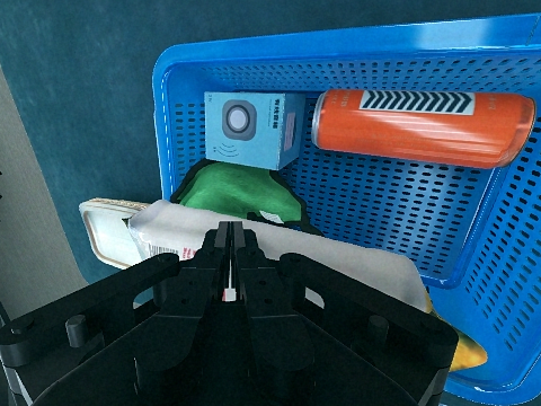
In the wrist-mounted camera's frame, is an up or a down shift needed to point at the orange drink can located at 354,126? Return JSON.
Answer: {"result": "up"}
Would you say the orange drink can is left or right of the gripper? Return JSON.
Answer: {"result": "right"}
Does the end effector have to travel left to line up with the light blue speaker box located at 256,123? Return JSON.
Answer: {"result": false}
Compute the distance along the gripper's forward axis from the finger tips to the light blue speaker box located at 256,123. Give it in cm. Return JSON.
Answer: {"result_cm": 12.4}
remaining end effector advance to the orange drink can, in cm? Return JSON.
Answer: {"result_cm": 9.6}
